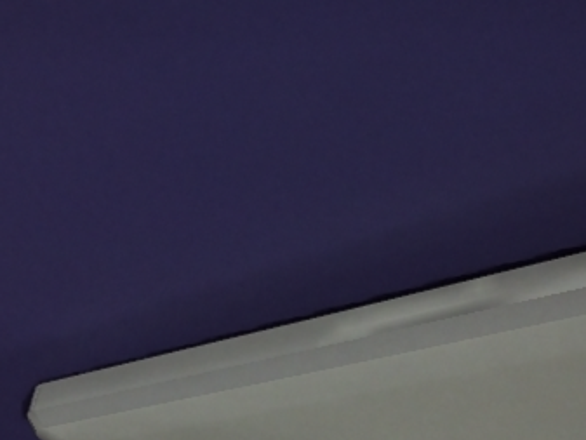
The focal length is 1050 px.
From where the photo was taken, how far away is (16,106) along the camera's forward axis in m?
0.096

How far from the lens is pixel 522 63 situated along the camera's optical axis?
0.282 feet

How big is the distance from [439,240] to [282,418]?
2.6cm

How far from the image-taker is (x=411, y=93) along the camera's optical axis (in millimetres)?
89

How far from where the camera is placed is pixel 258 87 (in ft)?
0.298

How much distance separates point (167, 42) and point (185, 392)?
4.3cm

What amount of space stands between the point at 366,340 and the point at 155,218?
0.024 meters

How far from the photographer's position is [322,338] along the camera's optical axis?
0.351 feet

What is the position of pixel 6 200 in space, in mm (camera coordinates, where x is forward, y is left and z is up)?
(106, 29, 2)

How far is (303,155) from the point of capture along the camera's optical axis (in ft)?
0.316

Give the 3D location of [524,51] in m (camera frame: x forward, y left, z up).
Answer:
(0.085, -0.018, 0.013)

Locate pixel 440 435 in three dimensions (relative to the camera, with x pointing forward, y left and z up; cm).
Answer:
(11.0, -1.5, -2.2)

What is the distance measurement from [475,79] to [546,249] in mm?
22

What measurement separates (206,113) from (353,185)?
1.5 cm

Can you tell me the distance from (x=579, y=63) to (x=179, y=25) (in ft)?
0.105

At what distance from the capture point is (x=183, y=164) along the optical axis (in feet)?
0.325

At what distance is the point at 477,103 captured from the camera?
9.0cm

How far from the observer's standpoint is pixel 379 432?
0.364ft
